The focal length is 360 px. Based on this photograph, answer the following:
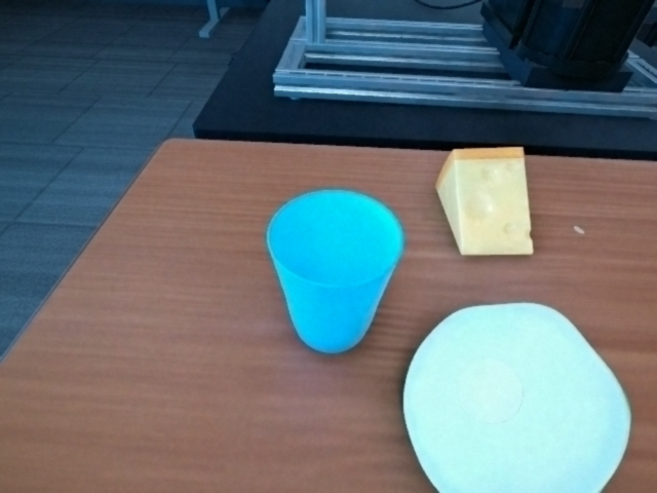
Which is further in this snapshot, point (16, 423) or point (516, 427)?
point (16, 423)

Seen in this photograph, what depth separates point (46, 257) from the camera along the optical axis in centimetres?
117.9

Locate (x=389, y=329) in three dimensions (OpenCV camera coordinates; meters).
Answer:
(0.026, 0.035, 0.153)

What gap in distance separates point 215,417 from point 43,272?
132.3 cm

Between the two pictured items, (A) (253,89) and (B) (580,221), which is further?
(A) (253,89)

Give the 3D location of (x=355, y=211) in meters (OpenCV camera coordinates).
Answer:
(0.010, -0.013, 0.132)

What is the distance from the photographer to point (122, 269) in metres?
0.172

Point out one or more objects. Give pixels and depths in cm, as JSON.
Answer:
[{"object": "blue plastic cup", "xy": [331, 247], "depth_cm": 14.5}, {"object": "cheese wedge", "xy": [478, 190], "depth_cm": 18.6}, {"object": "halved toy vegetable", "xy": [508, 404], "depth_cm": 9.7}]

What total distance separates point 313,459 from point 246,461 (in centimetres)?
2.2

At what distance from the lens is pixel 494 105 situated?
337 mm

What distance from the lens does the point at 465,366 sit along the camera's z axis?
0.110 m

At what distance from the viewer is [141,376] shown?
0.449 ft

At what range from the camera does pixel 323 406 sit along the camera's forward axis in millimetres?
131

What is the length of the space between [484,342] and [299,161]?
0.543 feet

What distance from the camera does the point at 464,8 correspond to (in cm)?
58.2

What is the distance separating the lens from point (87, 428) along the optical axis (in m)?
0.124

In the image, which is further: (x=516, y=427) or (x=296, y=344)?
(x=296, y=344)

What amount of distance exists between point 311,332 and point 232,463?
0.049m
